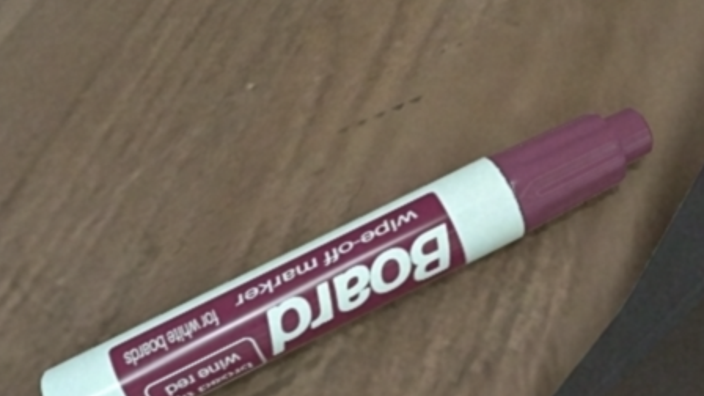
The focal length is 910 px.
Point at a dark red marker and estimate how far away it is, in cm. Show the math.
Position in the image: (373, 244)
Endpoints: (261, 265), (301, 345)
Span in pixels = √((301 − 261)² + (345 − 265)²) = 89 px
True span ≈ 1.7 cm
Distance from the camera = focal length × true span ÷ span in pixels = 910 × 1.7 ÷ 89 = 17.4 cm
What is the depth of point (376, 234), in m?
0.168
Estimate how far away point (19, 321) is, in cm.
19.0
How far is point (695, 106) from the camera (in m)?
0.196
